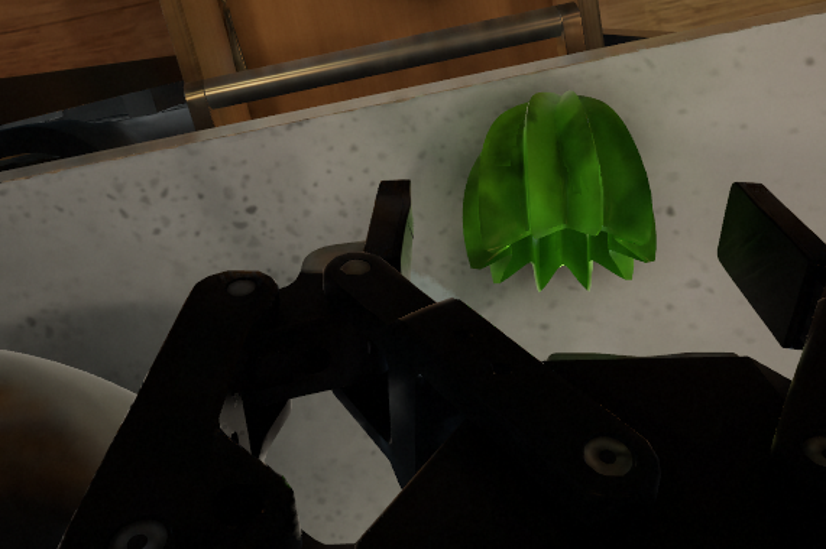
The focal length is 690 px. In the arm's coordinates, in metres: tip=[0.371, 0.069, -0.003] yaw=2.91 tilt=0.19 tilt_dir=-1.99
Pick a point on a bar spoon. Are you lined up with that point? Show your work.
Bar spoon: pixel (236, 51)
Spot straight below the gripper: (556, 194)
Error right in the picture ~ -0.166 m
Error up in the picture ~ 0.019 m
Picture right, in the arm's axes = (cos(yaw), sin(yaw)) = (cos(2.91), sin(2.91)) = (-0.973, 0.230)
Picture up, in the arm's axes = (-sin(yaw), cos(yaw)) = (-0.230, -0.973)
Move = error right * picture right + error up * picture up = -0.166 * (-0.973, 0.230) + 0.019 * (-0.230, -0.973) = (0.157, -0.057) m
Target = tip + move = (0.371, 0.069) + (0.157, -0.057) = (0.528, 0.012) m
Length of the move = sqrt(0.157**2 + (-0.057)**2) = 0.167 m
Lined up (within 0.02 m)? 0.167 >= 0.02, so no
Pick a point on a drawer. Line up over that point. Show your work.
Drawer: pixel (540, 26)
Spot straight below the gripper: (556, 194)
Error right in the picture ~ 0.017 m, after correcting for the viewing angle (in raw pixels, the point is left of the landing spot)
Error up in the picture ~ 0.042 m
Picture right, in the arm's axes = (cos(yaw), sin(yaw)) = (cos(2.91), sin(2.91)) = (-0.973, 0.230)
Picture up, in the arm's axes = (-sin(yaw), cos(yaw)) = (-0.230, -0.973)
Move = error right * picture right + error up * picture up = 0.017 * (-0.973, 0.230) + 0.042 * (-0.230, -0.973) = (-0.026, -0.037) m
Target = tip + move = (0.371, 0.069) + (-0.026, -0.037) = (0.345, 0.032) m
Length of the move = sqrt((-0.026)**2 + (-0.037)**2) = 0.045 m
Lined up before the move (within 0.02 m)? 0.045 >= 0.02, so no
